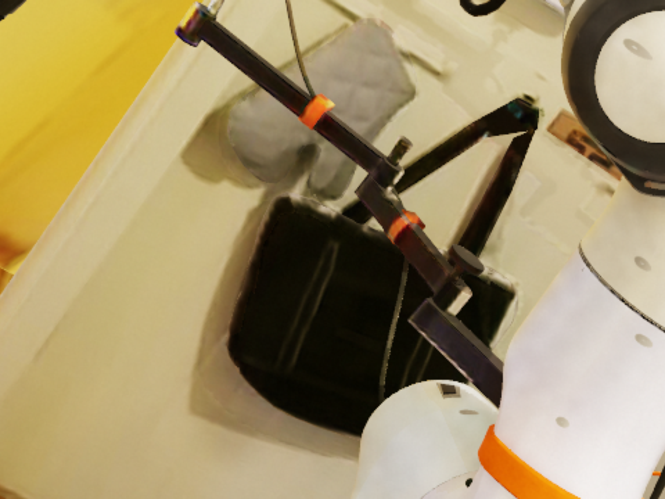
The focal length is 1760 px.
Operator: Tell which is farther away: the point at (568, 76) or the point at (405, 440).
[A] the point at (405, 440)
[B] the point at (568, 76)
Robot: A
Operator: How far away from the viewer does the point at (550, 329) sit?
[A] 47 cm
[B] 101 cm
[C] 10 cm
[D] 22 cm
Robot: B
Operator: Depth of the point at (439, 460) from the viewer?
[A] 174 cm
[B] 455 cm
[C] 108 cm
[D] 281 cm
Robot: C
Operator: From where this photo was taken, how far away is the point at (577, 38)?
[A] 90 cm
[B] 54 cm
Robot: A
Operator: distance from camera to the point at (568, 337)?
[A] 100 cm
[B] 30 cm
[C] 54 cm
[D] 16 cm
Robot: A
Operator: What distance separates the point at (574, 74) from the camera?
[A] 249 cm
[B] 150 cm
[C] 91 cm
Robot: C
